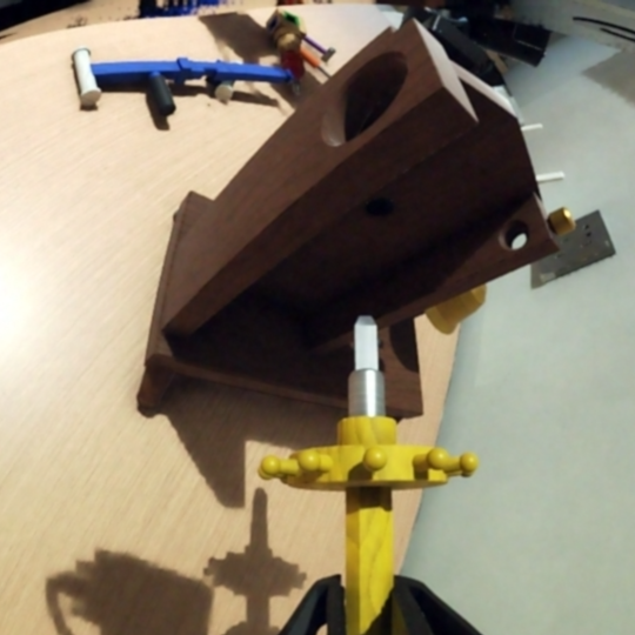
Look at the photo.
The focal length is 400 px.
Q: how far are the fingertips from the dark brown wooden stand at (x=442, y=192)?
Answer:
13.0 centimeters, roughly.
